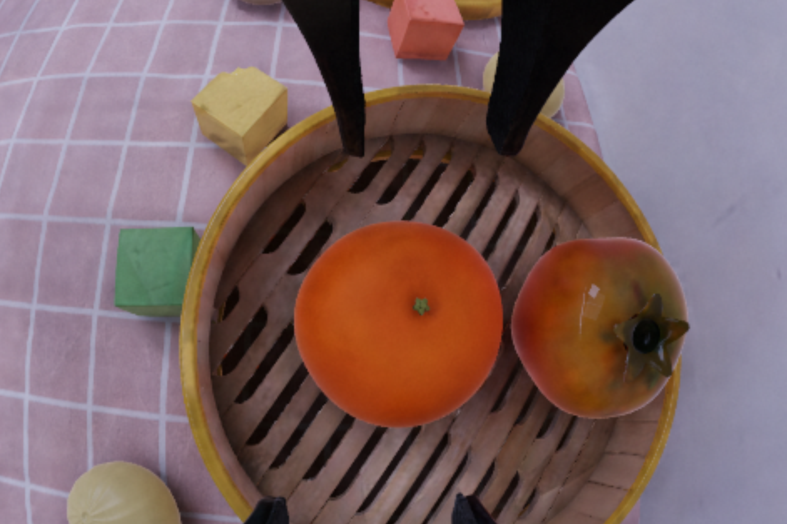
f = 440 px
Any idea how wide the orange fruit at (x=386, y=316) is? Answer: I'd put it at 2.8 inches.
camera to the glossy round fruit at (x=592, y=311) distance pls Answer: 5.3 inches.
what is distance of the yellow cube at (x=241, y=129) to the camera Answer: Its depth is about 7.6 inches.
